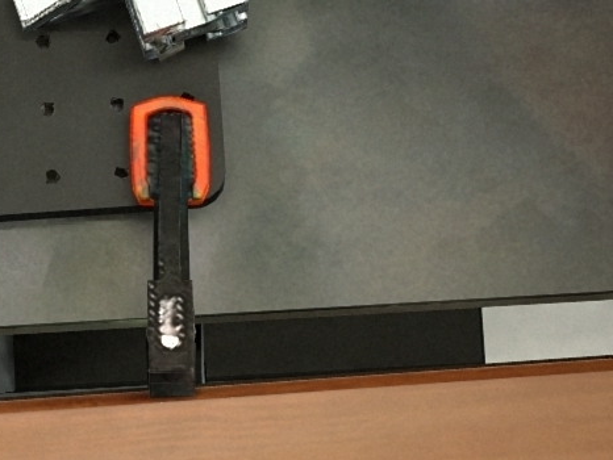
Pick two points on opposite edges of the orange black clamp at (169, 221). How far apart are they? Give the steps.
Actual span ≈ 11.0 cm
Opposite edges: (169, 97), (169, 398)
Span in pixels = 398 - 97 = 301 px
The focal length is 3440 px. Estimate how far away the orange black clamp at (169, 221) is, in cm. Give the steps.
Depth = focal length · actual span / span in pixels = 3440 · 11.0 / 301 = 125.7 cm
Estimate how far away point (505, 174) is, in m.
1.260
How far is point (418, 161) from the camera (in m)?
1.262
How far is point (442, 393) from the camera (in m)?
1.227
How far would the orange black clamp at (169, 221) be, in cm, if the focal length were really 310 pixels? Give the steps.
Depth = focal length · actual span / span in pixels = 310 · 11.0 / 301 = 11.3 cm
